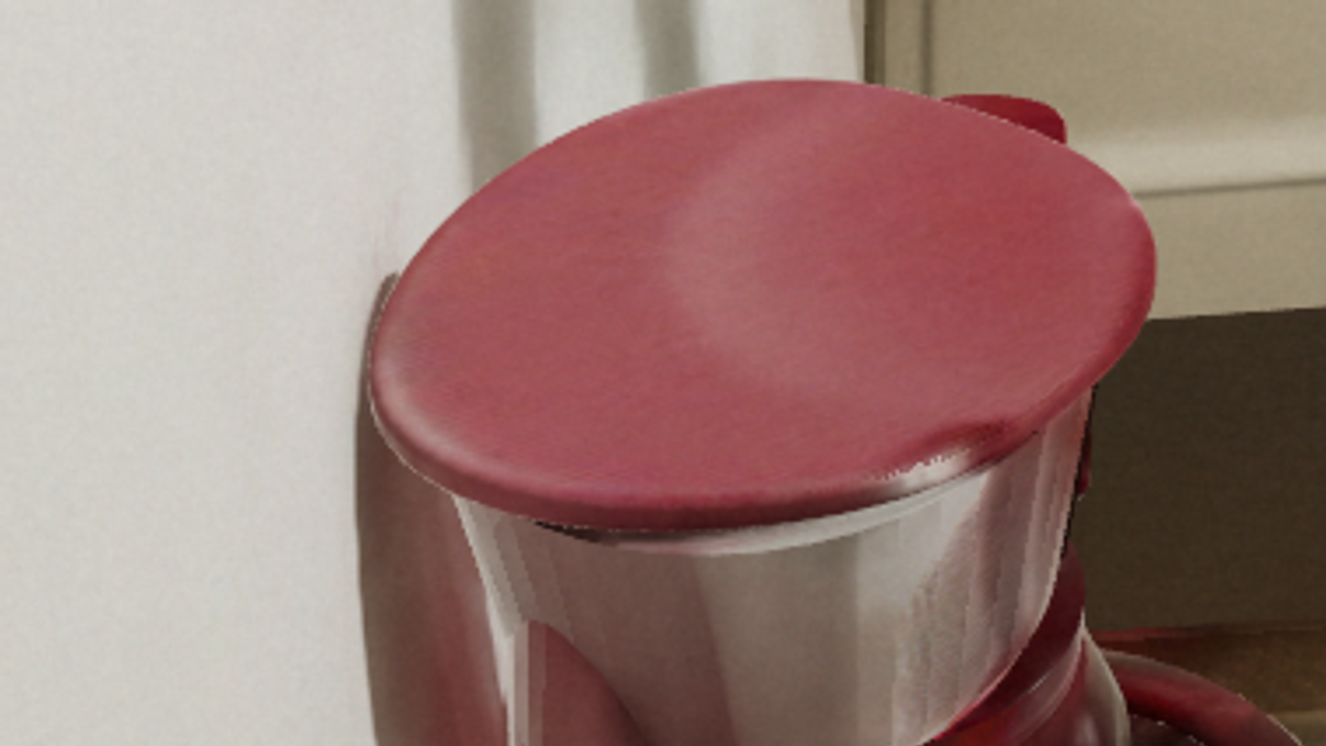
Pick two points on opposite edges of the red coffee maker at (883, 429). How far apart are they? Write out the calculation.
Physical size ≈ 15.5 cm
Opposite edges: (472, 549), (1115, 363)
Size in the image = √((1115 − 472)² + (549 − 363)²) = 669 px
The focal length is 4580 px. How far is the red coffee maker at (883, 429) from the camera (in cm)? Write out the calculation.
Depth = focal length × physical size ÷ size in the image = 4580 × 15.5 ÷ 669 = 106.1 cm
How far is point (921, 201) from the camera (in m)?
1.090
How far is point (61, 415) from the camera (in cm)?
78.9
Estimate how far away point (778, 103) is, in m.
1.122
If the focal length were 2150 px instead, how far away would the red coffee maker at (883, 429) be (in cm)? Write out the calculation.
Depth = focal length × physical size ÷ size in the image = 2150 × 15.5 ÷ 669 = 49.8 cm
